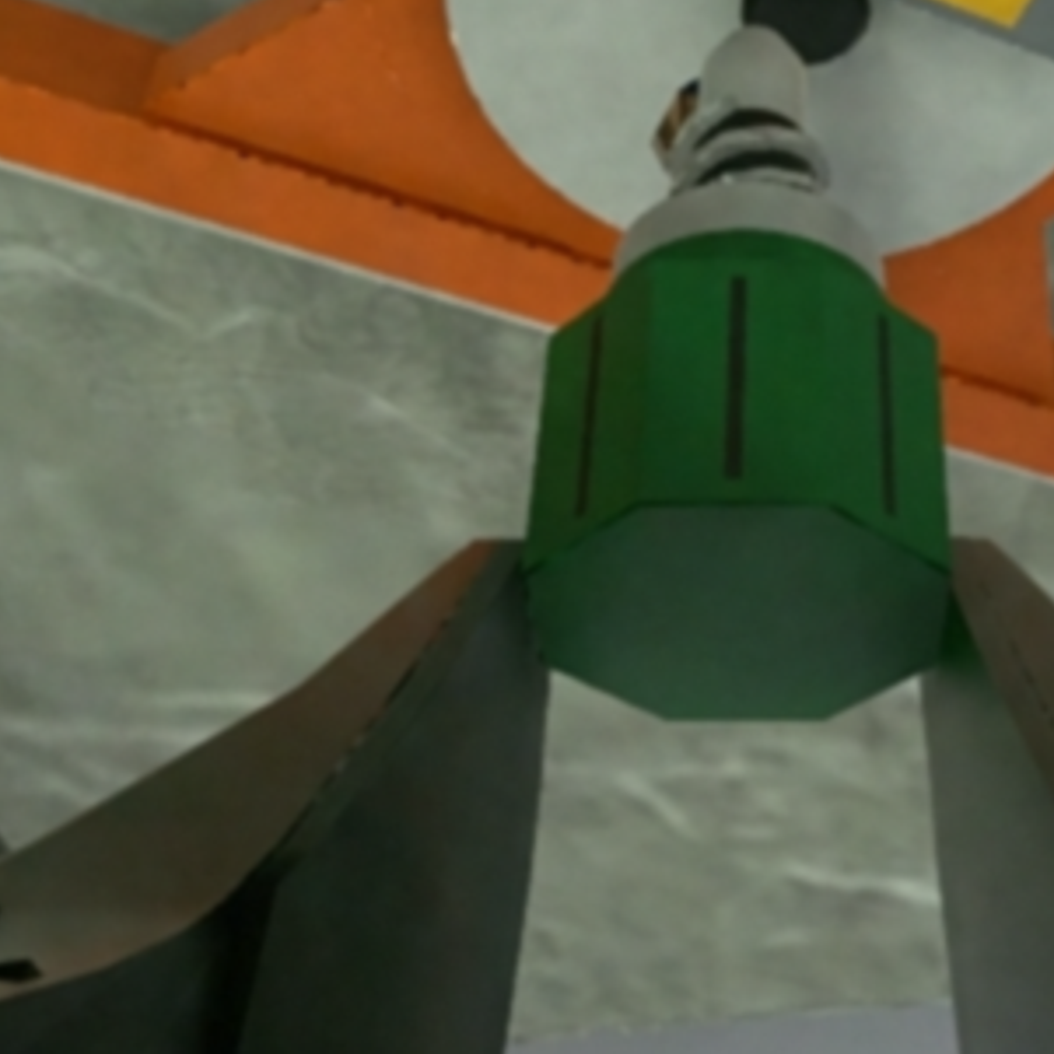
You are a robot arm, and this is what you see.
- width (the green fastener) (mm): 30
- closer: the green fastener or the plate: green fastener
- spatial distance the plate at (x=985, y=57) to the green fastener at (x=751, y=323) (mm): 84
